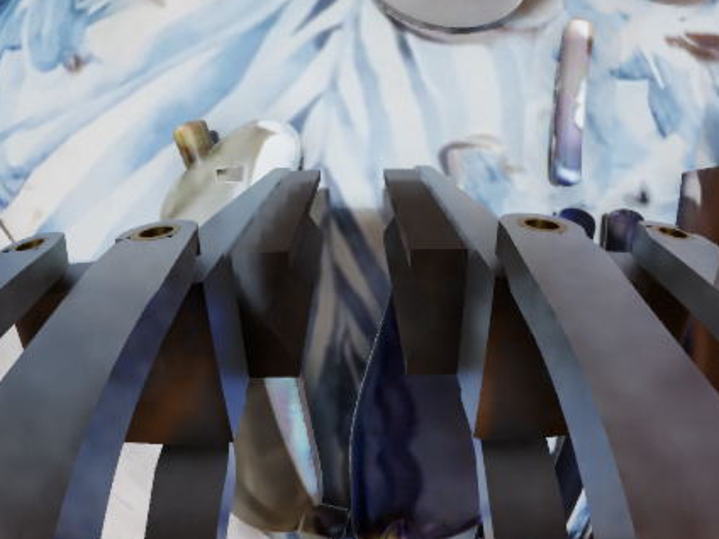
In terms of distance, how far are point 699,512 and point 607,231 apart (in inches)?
5.74

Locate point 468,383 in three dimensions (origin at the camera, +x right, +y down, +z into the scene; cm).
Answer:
(1.4, 1.5, 6.0)

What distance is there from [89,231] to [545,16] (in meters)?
0.172

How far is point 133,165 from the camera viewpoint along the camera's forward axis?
0.147 meters

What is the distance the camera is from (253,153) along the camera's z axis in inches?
5.18

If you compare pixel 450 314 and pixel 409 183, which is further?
pixel 409 183

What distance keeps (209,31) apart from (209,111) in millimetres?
29

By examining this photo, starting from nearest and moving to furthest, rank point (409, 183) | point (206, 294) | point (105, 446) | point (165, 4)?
1. point (105, 446)
2. point (206, 294)
3. point (409, 183)
4. point (165, 4)

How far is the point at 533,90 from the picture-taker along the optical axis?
0.482ft

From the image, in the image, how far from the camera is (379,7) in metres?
0.145

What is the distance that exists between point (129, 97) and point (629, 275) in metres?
0.157

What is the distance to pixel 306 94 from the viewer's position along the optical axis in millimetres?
147

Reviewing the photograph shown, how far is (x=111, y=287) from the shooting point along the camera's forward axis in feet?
0.121

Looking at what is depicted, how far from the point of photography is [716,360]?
0.114 m

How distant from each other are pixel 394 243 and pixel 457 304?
0.149 feet

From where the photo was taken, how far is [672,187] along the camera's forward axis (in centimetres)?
14.9

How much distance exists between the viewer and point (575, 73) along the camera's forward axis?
0.451ft

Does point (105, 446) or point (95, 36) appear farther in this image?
point (95, 36)

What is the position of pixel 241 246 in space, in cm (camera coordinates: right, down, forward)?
(-1.6, -0.3, 6.4)

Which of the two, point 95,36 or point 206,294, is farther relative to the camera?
point 95,36

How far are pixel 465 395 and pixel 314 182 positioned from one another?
59mm

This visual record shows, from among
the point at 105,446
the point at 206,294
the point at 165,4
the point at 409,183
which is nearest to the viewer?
the point at 105,446

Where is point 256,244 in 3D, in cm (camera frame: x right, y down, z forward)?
(-1.4, -0.3, 6.4)
